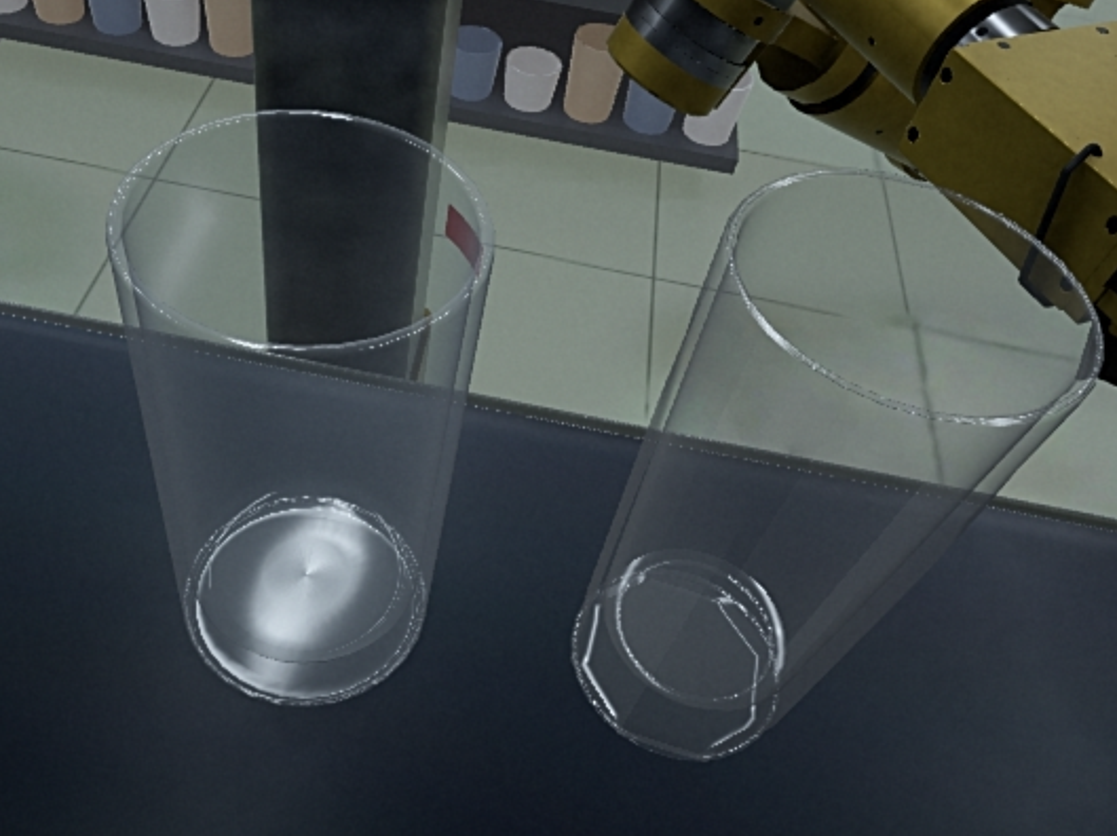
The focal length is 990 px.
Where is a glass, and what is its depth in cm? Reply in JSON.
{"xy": [300, 269], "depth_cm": 22.9}
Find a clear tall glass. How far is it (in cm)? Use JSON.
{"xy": [818, 372], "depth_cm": 15.6}
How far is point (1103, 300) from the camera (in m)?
0.30
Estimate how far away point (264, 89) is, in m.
0.76
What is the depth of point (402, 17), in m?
0.69
